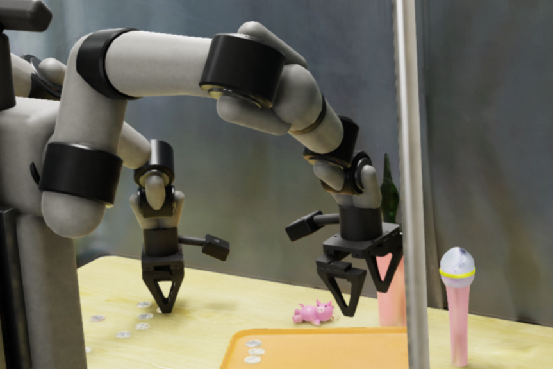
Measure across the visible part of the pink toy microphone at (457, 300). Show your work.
Actual size ≈ 18.3 cm
Edge pixels: (457, 247), (457, 367)
Size in pixels = 367 - 247 = 120 px
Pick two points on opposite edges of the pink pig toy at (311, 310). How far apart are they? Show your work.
Actual size ≈ 6.3 cm
Edge pixels: (295, 309), (333, 313)
Size in pixels = sqrt((333 - 295)^2 + (313 - 309)^2) = 38 px
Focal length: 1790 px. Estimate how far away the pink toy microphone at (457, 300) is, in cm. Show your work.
Depth = focal length * actual size / size in pixels = 1790 * 18.3 / 120 = 273.0 cm
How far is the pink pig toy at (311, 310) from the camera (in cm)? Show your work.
Depth = focal length * actual size / size in pixels = 1790 * 6.3 / 38 = 296.8 cm
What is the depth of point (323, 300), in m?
2.916
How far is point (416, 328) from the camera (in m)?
1.822
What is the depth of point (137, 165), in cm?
276.2
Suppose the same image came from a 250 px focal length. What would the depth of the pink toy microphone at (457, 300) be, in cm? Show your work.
Depth = focal length * actual size / size in pixels = 250 * 18.3 / 120 = 38.1 cm
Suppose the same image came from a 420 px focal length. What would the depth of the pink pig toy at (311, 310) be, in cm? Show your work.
Depth = focal length * actual size / size in pixels = 420 * 6.3 / 38 = 69.6 cm
